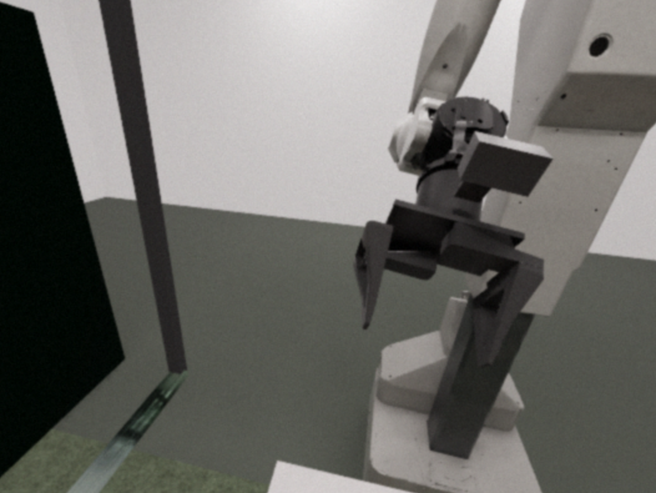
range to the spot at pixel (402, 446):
99.2cm.
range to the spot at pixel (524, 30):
82.9cm.
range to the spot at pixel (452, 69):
71.6cm.
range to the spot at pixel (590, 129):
64.6cm.
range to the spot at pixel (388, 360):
121.9cm.
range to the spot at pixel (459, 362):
88.4cm.
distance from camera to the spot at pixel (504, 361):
84.1cm.
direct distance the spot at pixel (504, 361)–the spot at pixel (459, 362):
10.7cm.
